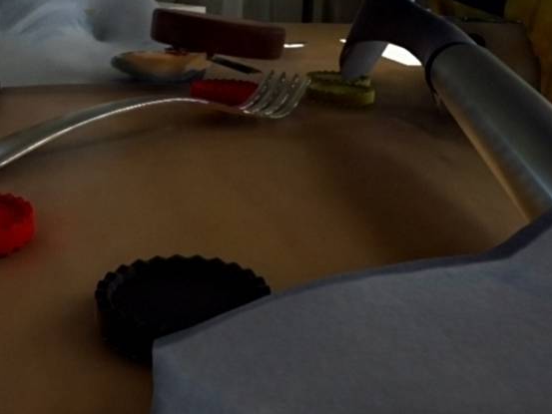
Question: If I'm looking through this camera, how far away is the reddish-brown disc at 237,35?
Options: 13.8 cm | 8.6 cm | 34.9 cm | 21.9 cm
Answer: 34.9 cm

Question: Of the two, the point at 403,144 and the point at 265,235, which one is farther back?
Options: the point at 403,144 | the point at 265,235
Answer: the point at 403,144

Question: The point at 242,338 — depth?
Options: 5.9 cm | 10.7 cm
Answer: 10.7 cm

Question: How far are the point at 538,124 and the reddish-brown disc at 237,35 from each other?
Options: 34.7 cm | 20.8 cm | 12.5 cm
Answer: 20.8 cm

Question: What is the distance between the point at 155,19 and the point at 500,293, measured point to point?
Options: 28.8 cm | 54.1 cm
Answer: 28.8 cm

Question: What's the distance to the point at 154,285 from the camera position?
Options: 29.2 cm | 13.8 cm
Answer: 13.8 cm

